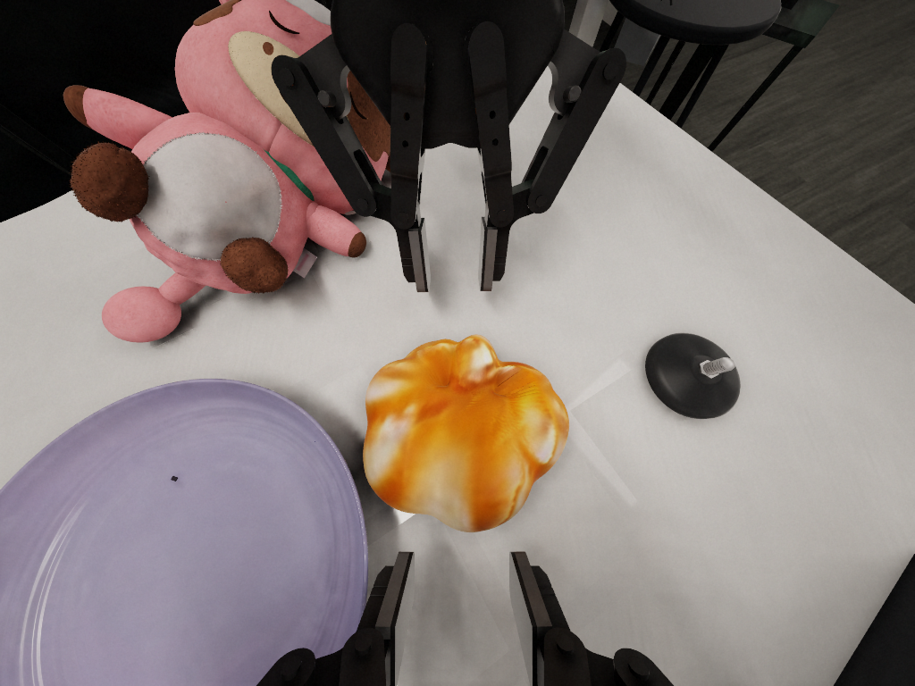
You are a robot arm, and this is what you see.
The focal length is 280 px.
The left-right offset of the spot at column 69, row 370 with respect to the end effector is 10.4 inches left.
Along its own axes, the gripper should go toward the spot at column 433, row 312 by 0.8 inches left and 5.0 inches up.
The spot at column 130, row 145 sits 11.4 inches from the gripper's fingertips.
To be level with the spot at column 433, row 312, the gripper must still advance 3.0 inches.
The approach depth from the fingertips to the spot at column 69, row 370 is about 2.6 inches.
